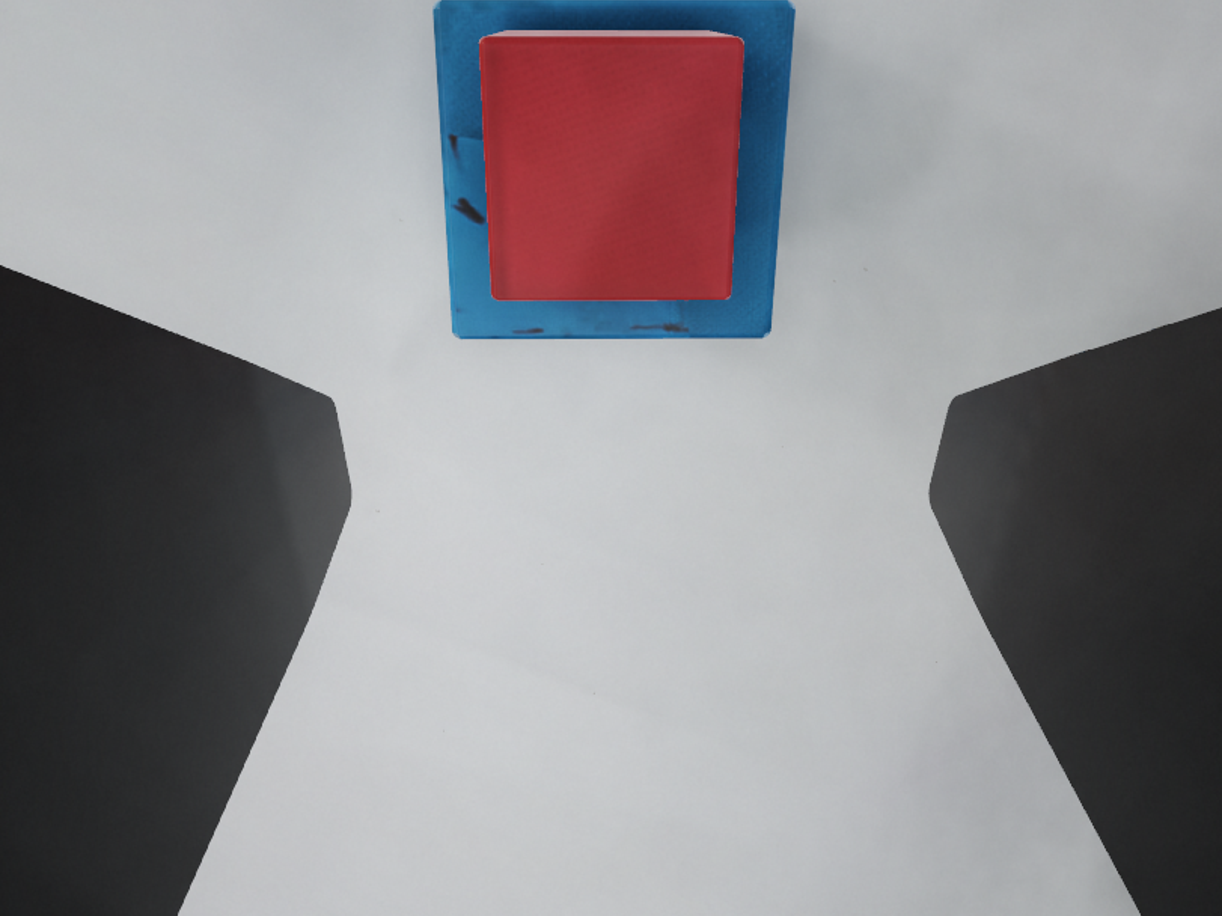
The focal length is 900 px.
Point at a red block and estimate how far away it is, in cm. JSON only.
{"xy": [615, 189], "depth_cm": 10.1}
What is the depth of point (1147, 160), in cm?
17.9
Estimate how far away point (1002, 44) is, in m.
0.171
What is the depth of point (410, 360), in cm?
19.3
